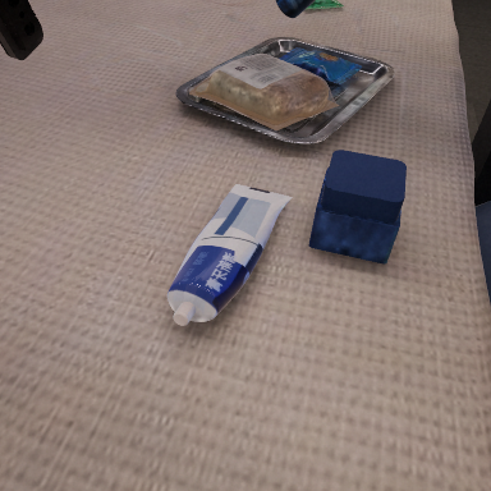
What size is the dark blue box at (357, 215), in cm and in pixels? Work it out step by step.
Physical size ≈ 8.3 cm
Opposite edges: (349, 256), (371, 154)
Size in the image = √((371 - 349)² + (256 - 154)²) = 104 px
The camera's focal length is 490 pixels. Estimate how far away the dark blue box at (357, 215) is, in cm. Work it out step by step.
Distance = focal length × physical size / size in the image = 490 × 8.3 / 104 = 39.1 cm
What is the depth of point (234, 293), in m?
0.34
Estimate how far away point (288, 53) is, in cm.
66.8
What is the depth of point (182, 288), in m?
0.31
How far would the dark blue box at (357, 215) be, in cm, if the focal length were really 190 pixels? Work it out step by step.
Distance = focal length × physical size / size in the image = 190 × 8.3 / 104 = 15.2 cm
